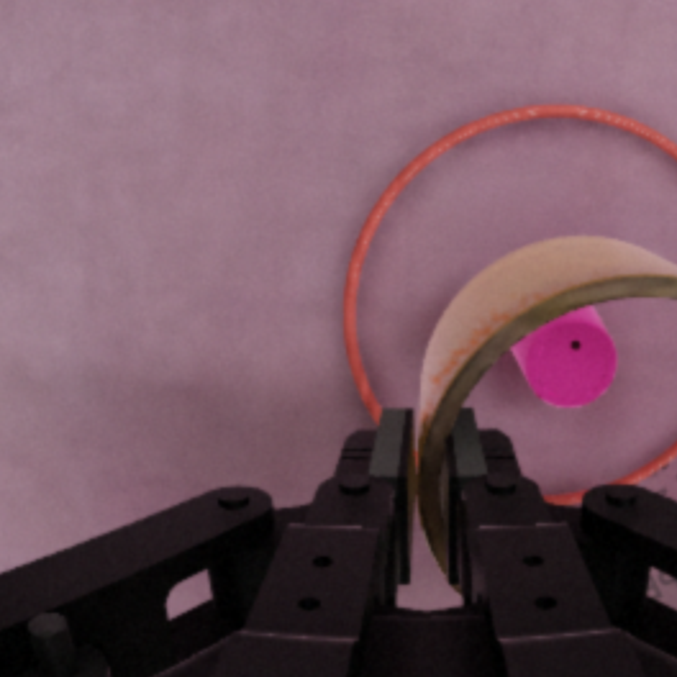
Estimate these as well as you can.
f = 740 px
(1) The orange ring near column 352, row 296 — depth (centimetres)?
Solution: 24.9
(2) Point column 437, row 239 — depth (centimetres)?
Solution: 24.5
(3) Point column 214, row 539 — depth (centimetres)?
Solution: 10.2
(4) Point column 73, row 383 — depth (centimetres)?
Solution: 27.7
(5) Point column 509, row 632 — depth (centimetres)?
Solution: 7.0
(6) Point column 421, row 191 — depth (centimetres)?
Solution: 24.1
